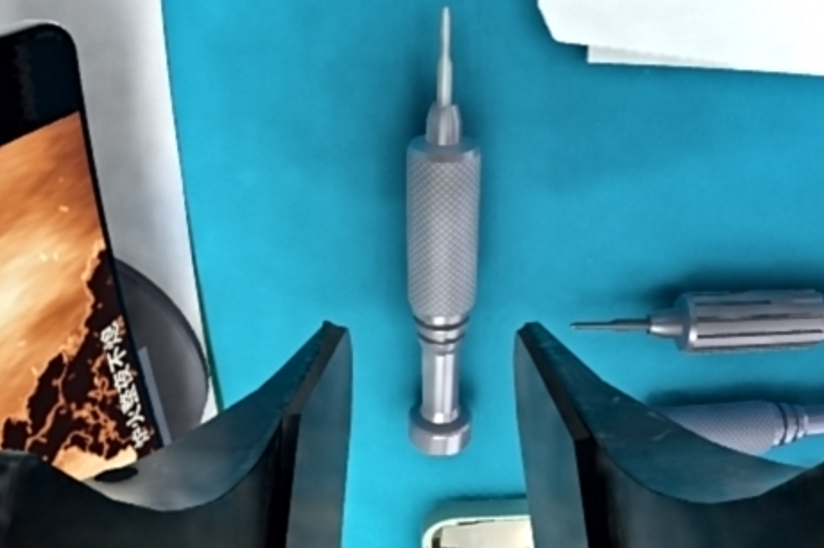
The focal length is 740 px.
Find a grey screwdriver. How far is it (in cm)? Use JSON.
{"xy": [430, 235], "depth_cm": 16.0}
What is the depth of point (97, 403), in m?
0.145
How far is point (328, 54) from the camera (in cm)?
15.7
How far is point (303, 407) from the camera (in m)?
0.092
